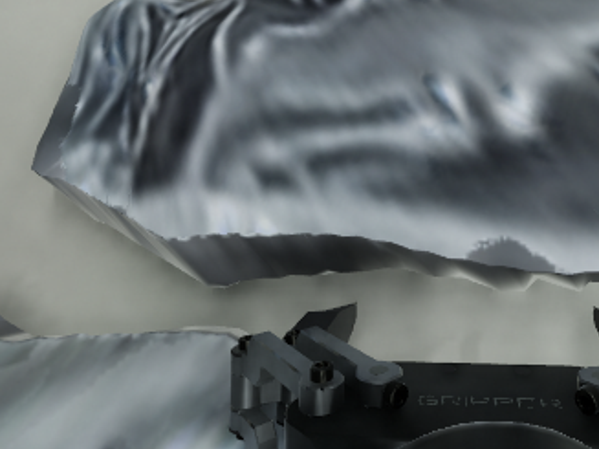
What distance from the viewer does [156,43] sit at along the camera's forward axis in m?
0.271

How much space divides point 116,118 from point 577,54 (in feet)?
0.743

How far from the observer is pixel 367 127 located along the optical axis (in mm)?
193

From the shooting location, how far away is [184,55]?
0.247 metres

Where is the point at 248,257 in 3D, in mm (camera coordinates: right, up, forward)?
(-16, -8, 212)

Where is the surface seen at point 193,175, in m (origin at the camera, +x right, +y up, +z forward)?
(-0.041, 0.027, 0.223)

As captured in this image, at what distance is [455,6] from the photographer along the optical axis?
183 mm

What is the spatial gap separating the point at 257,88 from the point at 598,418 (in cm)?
17.9

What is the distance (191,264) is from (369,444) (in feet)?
0.449

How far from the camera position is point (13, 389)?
22.5 centimetres

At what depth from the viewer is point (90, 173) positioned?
0.258 meters

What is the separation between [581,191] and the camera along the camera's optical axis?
0.493 ft

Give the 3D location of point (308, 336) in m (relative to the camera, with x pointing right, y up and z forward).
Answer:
(0.006, -0.028, 0.147)

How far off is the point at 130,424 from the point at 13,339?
0.192 ft

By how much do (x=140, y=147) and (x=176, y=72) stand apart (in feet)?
0.132

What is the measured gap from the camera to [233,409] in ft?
0.532

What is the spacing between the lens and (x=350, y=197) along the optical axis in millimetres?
185
